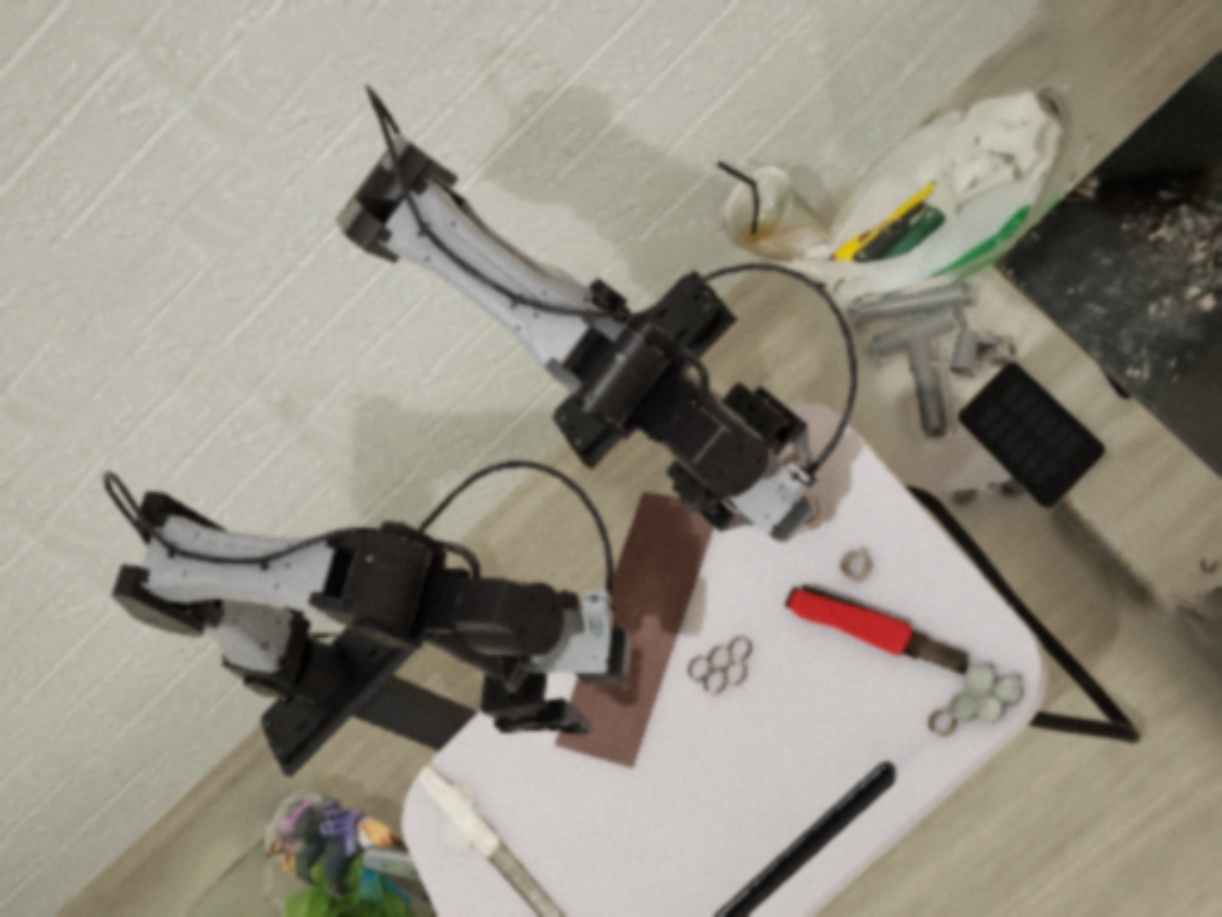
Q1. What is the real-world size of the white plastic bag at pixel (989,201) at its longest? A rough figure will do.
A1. 0.3 m

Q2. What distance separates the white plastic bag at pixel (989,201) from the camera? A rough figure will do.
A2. 1.9 m

